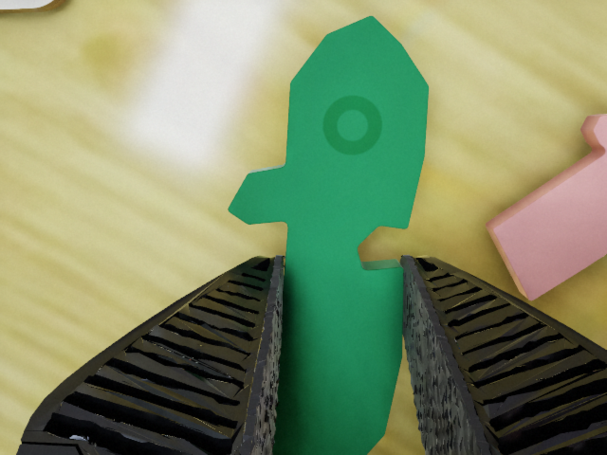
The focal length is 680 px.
Query: Say whether the surface at (347, 20) sits closer to the lens than the surface at (333, 276) does. Return a boolean.
Result: False
Query: Depth of the surface at (13, 92) from the viewer?
Result: Depth: 6.2 inches.
Query: Depth-wise, which is further back, the surface at (65, 153) or the surface at (346, 89)?
Result: The surface at (65, 153) is farther.
Query: Estimate depth: the surface at (317, 339).
Result: Its depth is about 4.8 inches.
Query: Say the depth of the surface at (469, 197).
Result: About 6.4 inches from the camera.
